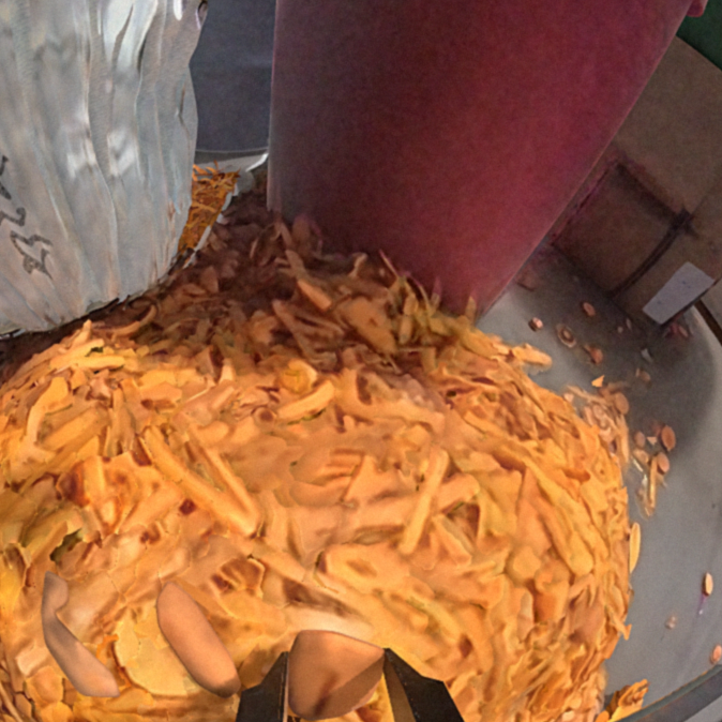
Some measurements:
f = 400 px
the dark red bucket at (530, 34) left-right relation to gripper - Right.
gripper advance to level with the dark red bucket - 2 centimetres.
